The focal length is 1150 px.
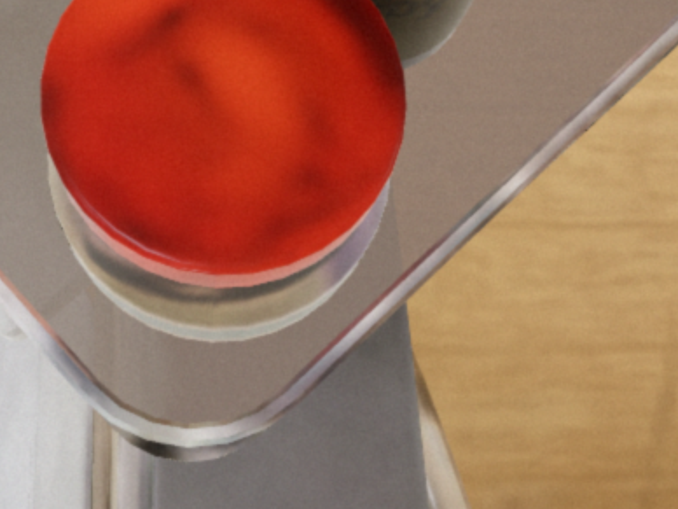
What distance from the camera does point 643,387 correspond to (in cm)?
124.5

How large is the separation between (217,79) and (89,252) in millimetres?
50

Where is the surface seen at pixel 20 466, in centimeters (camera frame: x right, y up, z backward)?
(-11.5, -7.6, -42.2)

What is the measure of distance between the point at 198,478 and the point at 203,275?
0.562 feet

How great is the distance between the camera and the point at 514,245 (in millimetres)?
1261

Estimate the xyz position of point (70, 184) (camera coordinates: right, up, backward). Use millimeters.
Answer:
(-46, 12, -199)

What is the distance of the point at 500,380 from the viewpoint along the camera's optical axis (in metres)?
1.233

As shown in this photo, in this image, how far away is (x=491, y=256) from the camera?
1.257 m

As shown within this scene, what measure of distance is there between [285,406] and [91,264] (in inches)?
2.55

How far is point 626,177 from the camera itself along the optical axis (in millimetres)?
1287

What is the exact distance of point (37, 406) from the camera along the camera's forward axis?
0.421 meters

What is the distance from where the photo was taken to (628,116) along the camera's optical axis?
1.300 m

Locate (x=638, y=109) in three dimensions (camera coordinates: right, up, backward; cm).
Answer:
(34.1, 16.5, -130.3)

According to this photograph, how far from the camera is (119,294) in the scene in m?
0.240

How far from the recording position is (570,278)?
49.60 inches
